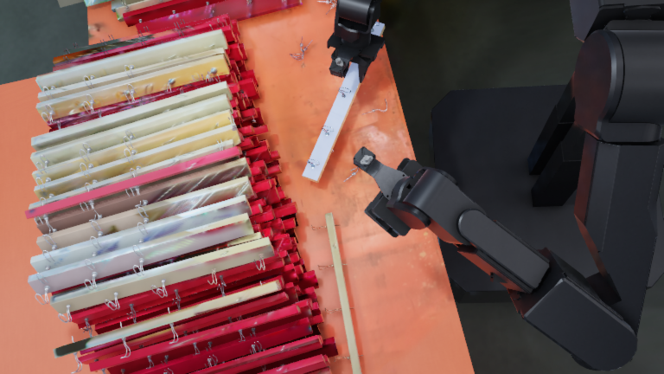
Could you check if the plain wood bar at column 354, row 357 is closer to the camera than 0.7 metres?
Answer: nope
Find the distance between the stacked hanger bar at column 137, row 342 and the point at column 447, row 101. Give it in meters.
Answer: 1.18
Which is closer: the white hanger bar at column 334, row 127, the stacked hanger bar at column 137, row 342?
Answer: stacked hanger bar
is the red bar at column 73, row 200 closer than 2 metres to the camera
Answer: yep
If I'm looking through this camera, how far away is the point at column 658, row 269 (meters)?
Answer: 1.69
